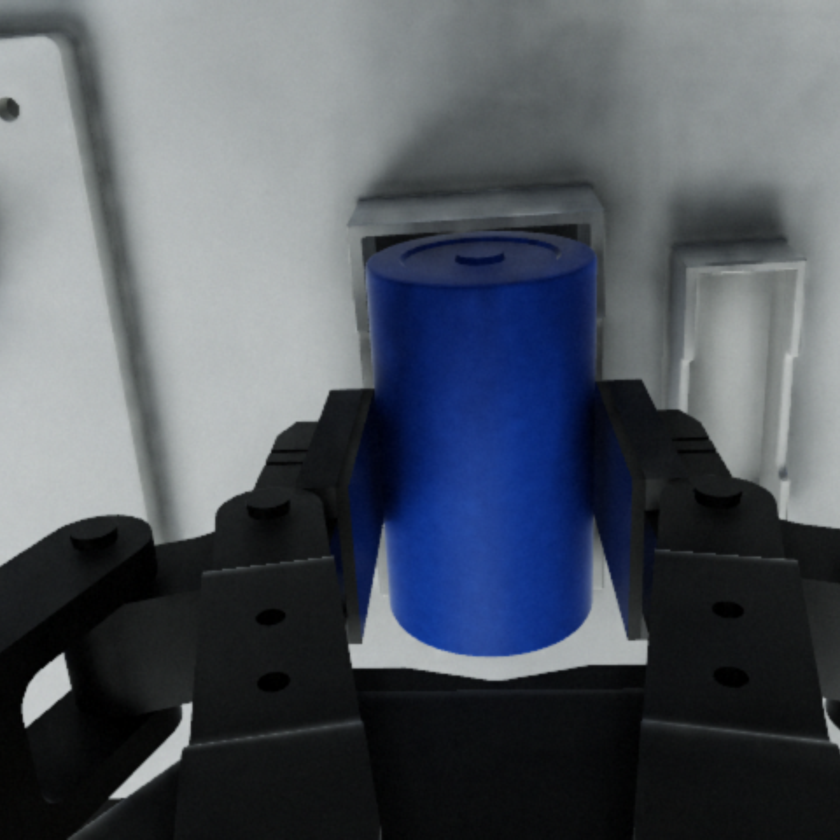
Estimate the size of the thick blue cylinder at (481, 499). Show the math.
True size: about 6.4 cm
Endpoints: (481, 231), (481, 656)
Size in pixels = 656 - 231 = 425 px
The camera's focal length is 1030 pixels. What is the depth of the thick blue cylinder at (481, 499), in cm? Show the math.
Distance from the camera = focal length * true size / size in pixels = 1030 * 6.4 / 425 = 15.5 cm
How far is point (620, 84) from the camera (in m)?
0.164
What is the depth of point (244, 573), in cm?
9.3
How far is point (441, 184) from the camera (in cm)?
17.2
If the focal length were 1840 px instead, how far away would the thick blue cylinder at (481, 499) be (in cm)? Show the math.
Distance from the camera = focal length * true size / size in pixels = 1840 * 6.4 / 425 = 27.7 cm
